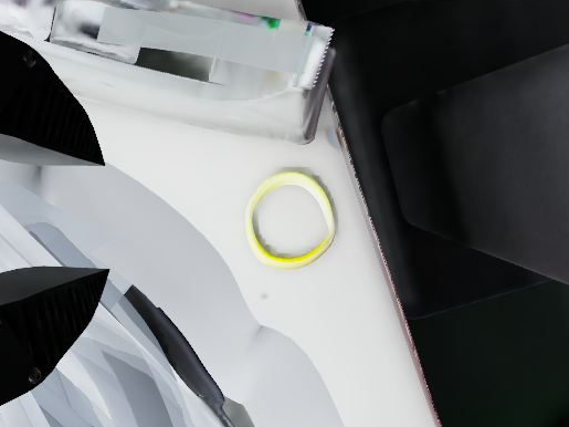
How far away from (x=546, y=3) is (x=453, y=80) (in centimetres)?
17.1

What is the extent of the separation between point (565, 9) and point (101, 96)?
2.408 ft

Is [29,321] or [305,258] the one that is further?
[305,258]

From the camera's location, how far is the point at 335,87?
832mm

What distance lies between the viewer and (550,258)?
16.51 inches

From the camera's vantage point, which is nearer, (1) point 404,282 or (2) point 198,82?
(2) point 198,82

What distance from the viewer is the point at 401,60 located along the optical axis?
808 millimetres

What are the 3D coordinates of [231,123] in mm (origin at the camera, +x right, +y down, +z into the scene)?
(-33, -56, 351)

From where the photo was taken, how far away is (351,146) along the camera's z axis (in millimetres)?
839

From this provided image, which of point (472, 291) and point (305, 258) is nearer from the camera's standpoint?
point (305, 258)

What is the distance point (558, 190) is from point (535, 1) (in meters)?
0.545

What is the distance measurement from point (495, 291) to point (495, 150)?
1.505ft

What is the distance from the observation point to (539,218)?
42.0cm

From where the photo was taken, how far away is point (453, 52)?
81.2 cm

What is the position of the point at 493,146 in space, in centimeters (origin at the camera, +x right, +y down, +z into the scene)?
(17.3, -5.5, 46.5)

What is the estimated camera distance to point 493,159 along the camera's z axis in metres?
0.472

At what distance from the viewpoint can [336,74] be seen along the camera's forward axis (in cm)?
82.3
